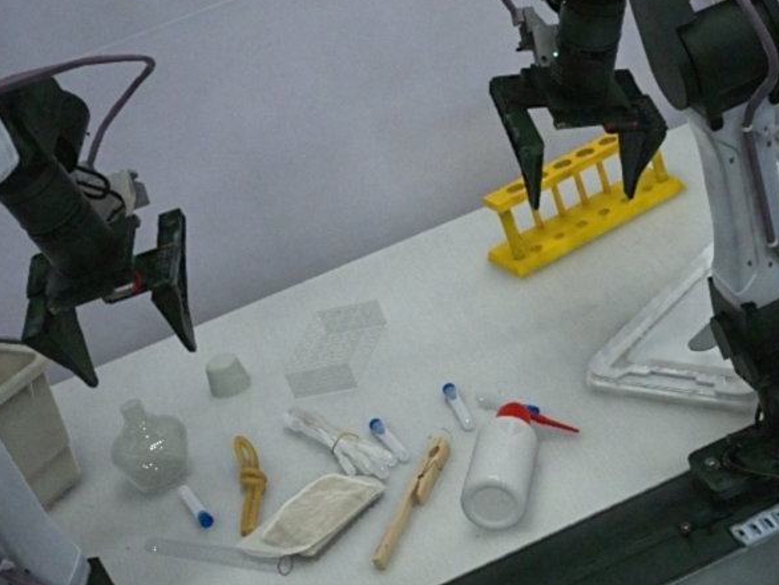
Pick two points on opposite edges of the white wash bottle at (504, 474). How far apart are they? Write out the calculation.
Real size: about 5.6 cm
Edges: (469, 465), (531, 481)
Size in pixels = sqrt((531 - 469)^2 + (481 - 465)^2) = 64 px
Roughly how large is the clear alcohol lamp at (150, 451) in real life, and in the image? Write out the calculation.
Real size: about 7.7 cm
Edges: (142, 490), (159, 415)
Size in pixels = sqrt((159 - 142)^2 + (490 - 415)^2) = 77 px
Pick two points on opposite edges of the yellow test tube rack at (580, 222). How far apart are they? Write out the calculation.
Real size: about 10.0 cm
Edges: (553, 161), (594, 237)
Size in pixels = sqrt((594 - 553)^2 + (237 - 161)^2) = 86 px
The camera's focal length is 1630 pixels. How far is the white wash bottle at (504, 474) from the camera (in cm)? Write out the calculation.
Depth = focal length * real size / size in pixels = 1630 * 5.6 / 64 = 142.6 cm
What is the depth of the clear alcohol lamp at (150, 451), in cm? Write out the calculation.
Depth = focal length * real size / size in pixels = 1630 * 7.7 / 77 = 163.0 cm
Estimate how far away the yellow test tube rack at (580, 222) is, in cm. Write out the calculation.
Depth = focal length * real size / size in pixels = 1630 * 10.0 / 86 = 189.5 cm
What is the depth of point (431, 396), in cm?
165.1
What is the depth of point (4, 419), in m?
1.615
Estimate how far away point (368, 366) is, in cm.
175.0
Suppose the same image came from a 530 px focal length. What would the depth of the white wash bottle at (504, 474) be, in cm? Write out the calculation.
Depth = focal length * real size / size in pixels = 530 * 5.6 / 64 = 46.4 cm
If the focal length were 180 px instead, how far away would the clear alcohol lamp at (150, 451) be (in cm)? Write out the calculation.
Depth = focal length * real size / size in pixels = 180 * 7.7 / 77 = 18.0 cm
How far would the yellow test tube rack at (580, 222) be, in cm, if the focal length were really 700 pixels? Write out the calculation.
Depth = focal length * real size / size in pixels = 700 * 10.0 / 86 = 81.4 cm
